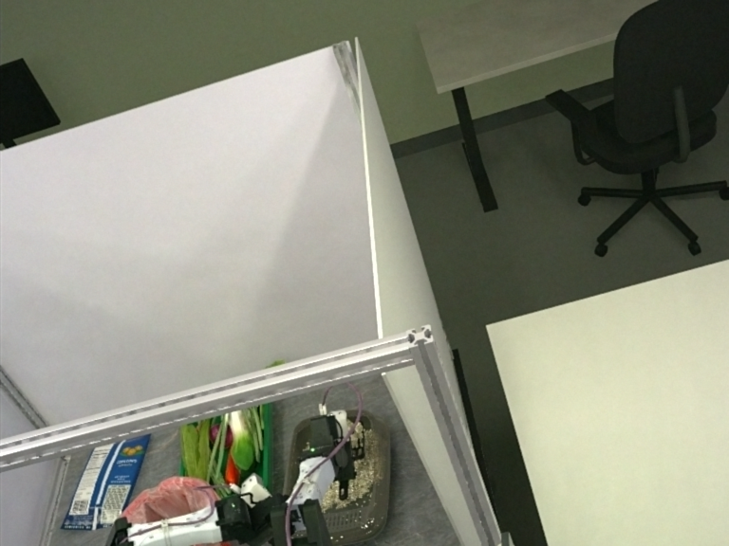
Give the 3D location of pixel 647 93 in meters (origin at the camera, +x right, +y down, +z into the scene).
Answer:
(0.992, -0.630, 3.011)

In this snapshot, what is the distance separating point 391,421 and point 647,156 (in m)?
1.620

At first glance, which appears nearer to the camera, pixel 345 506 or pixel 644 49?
pixel 345 506

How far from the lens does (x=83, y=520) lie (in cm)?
229.7

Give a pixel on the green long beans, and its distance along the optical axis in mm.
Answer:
(222,429), 2269 mm

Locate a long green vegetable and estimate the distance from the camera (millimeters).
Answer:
(196, 463), 2228 millimeters

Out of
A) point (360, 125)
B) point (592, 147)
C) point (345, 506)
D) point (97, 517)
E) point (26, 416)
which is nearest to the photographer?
point (360, 125)

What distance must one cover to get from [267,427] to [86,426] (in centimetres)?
123.0

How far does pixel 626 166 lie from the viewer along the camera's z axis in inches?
128.01

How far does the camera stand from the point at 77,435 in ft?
3.472

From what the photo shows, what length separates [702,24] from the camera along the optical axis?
2.888 metres

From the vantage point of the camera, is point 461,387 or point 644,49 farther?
point 644,49

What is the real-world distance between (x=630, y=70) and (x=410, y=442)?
5.065 feet

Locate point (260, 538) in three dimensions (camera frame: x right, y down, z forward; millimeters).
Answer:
(-217, 556, 1797)

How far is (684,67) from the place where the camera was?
2993 mm

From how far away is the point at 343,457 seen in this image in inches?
74.64

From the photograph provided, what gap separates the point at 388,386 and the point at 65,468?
5.621 feet

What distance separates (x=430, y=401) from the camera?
1.062 metres

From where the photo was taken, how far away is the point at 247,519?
1.756 m
